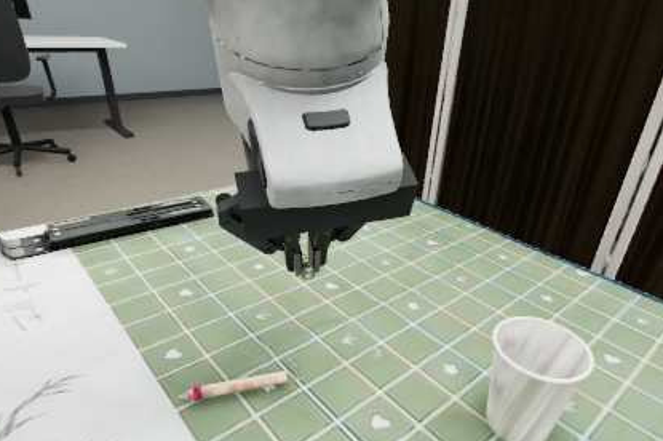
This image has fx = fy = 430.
Next: overall length of the white cup. Answer: Around 102 mm.
please estimate depth for the long black rail Answer: Around 594 mm.
The white cup — depth? Answer: Around 323 mm.
Distance between the white cup at (x=526, y=409) and the long black rail at (x=55, y=230) please Answer: Around 631 mm.
